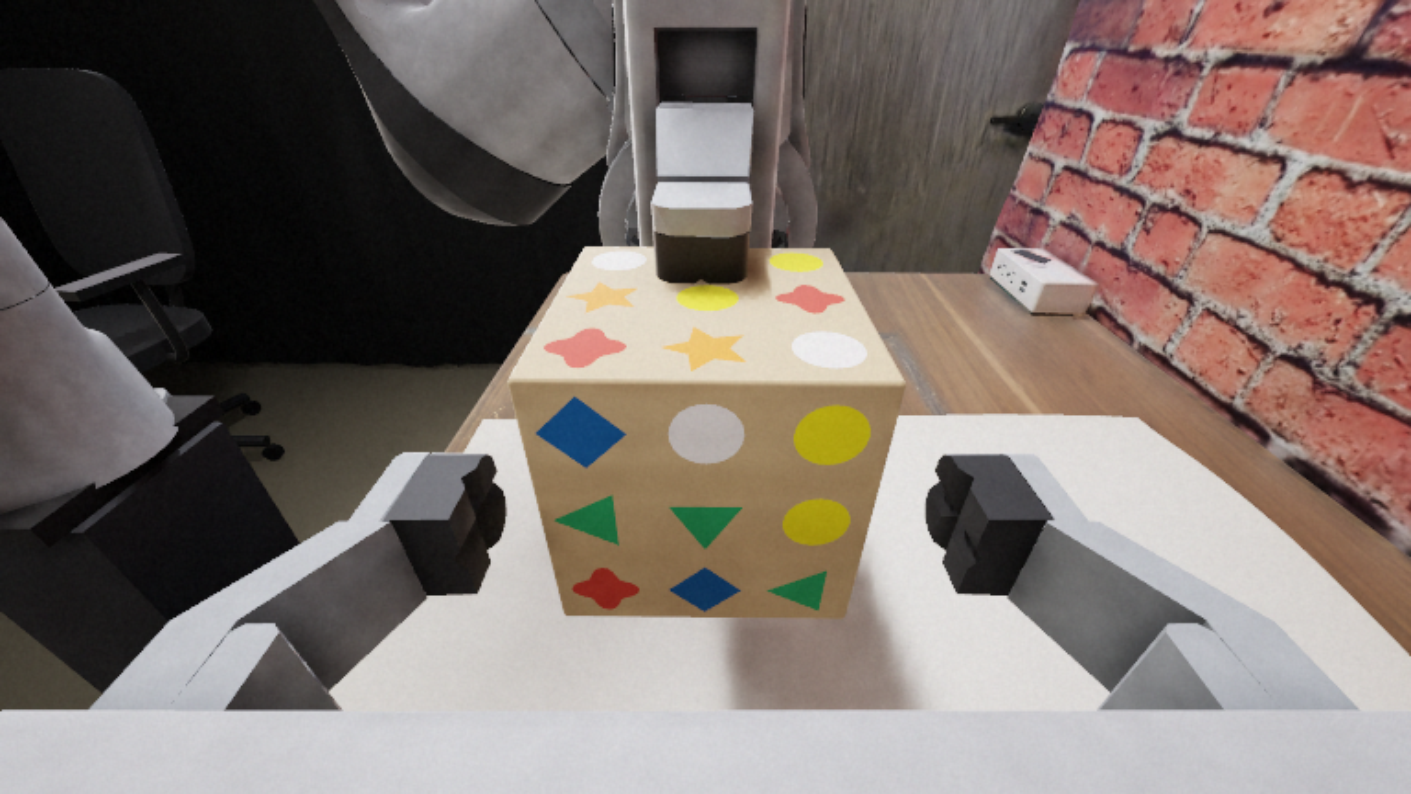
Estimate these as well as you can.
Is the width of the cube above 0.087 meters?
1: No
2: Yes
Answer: 1: No
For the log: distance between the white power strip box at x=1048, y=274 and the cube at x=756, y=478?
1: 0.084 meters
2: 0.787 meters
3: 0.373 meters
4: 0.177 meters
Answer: 2: 0.787 meters
